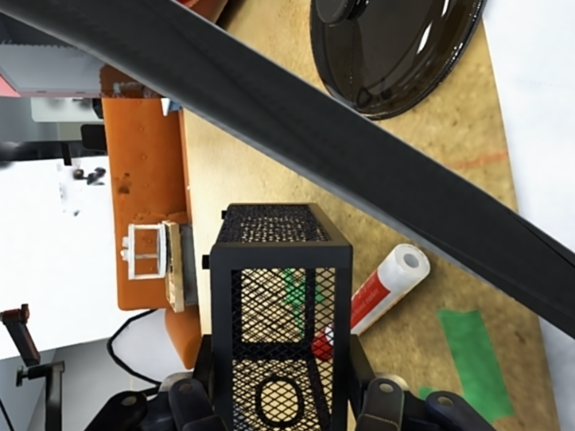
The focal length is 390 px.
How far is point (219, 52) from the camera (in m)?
0.02
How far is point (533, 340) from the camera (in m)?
0.14
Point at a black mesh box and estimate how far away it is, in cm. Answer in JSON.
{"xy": [328, 250], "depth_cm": 16.1}
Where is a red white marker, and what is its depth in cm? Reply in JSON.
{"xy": [374, 299], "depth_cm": 19.6}
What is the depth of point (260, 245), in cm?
16.2
